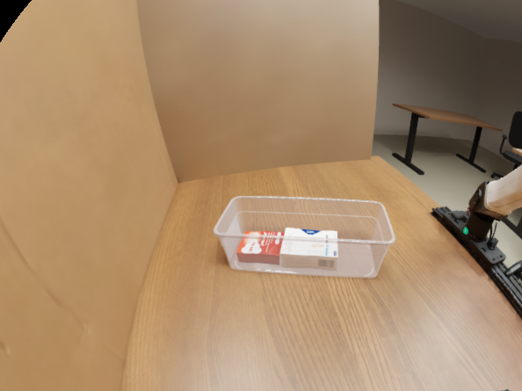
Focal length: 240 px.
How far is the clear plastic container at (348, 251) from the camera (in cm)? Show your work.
Real size ≈ 32.3 cm
Edges: (213, 231), (394, 240)
Apparent size = sqrt((394 - 213)^2 + (240 - 231)^2) = 181 px
Depth = focal length * real size / apparent size = 240 * 32.3 / 181 = 42.8 cm
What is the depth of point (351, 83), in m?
0.73
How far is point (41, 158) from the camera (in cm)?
17.9
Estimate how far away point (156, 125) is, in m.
0.63
